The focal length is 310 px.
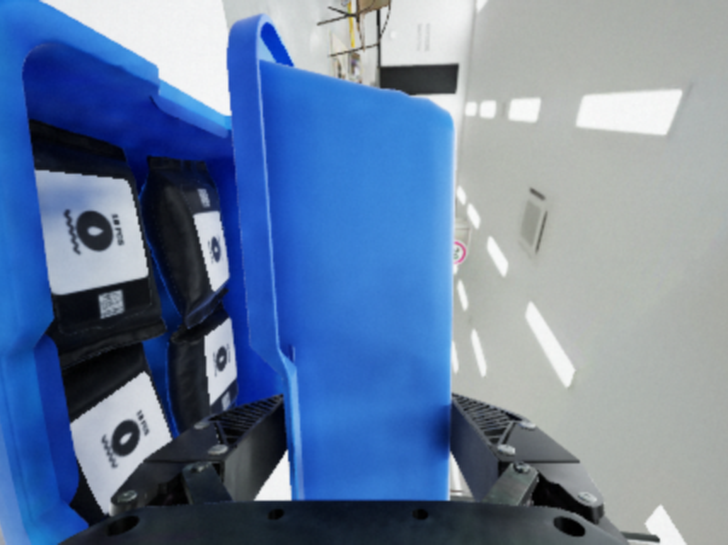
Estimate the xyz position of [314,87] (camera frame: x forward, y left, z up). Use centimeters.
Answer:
(10.9, 1.7, 6.5)

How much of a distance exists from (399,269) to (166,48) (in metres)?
0.305

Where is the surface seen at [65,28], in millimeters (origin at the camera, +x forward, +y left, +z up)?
(120, 111, 92)

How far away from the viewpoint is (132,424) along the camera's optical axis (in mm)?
209

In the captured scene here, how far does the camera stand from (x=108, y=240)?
18.9 centimetres

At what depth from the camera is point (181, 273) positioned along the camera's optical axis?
243 mm

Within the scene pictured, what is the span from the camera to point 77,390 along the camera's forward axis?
0.602 ft

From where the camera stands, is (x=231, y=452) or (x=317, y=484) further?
(x=317, y=484)

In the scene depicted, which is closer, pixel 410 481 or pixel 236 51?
pixel 236 51

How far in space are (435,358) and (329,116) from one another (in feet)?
0.344

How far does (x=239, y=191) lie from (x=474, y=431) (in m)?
0.116

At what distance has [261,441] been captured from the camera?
0.120 meters

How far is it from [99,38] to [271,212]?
0.111 meters

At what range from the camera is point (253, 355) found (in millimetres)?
350

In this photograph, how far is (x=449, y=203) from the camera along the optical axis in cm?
12.4

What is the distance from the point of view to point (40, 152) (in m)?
0.166

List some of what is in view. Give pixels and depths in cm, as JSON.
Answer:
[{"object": "blue bin", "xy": [348, 240], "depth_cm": 11.7}, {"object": "black package", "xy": [176, 195], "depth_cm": 23.4}]
